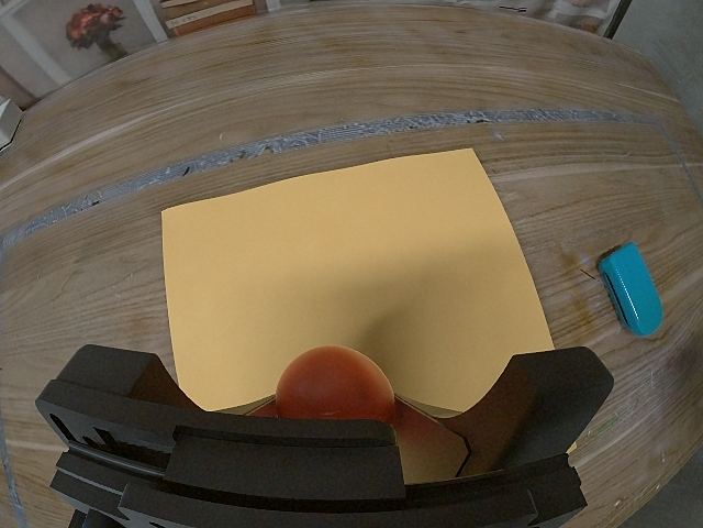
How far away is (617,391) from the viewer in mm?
226

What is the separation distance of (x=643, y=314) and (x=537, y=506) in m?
0.313

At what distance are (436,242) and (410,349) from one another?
0.293ft

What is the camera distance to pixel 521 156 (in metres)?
0.300

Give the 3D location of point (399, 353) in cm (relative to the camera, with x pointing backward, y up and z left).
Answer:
(-23.3, -6.6, -3.5)

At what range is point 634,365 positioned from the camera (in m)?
0.233

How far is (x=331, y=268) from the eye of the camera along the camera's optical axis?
0.824 ft

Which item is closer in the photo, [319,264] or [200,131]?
[319,264]

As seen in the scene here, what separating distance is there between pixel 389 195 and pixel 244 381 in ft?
0.622

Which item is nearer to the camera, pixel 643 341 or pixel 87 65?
pixel 643 341

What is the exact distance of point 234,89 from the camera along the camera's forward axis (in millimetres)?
314

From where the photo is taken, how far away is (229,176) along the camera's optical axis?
0.277 metres

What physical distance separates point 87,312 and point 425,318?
300 mm

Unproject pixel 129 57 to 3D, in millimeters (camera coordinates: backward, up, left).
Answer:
(-343, 310, 335)

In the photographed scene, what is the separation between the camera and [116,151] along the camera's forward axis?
28.6cm

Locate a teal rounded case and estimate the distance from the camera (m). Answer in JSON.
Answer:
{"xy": [636, 296], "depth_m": 0.225}

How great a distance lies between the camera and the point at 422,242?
261 millimetres

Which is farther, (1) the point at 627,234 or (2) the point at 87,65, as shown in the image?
(2) the point at 87,65
